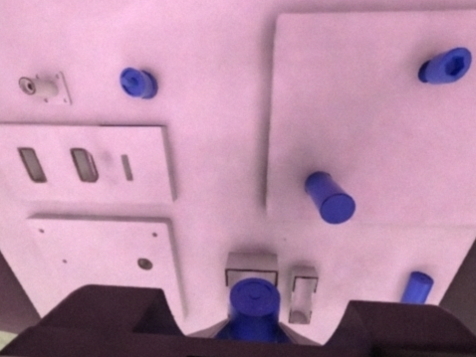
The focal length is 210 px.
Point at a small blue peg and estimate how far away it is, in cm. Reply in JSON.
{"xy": [430, 72], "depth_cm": 9.3}
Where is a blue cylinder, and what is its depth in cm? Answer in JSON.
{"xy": [327, 202], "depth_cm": 9.6}
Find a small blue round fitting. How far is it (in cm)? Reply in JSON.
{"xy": [141, 78], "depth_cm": 10.9}
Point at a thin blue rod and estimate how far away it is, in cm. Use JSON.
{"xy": [422, 287], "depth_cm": 15.8}
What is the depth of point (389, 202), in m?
0.131
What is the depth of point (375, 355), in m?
0.036
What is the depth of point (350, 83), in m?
0.106
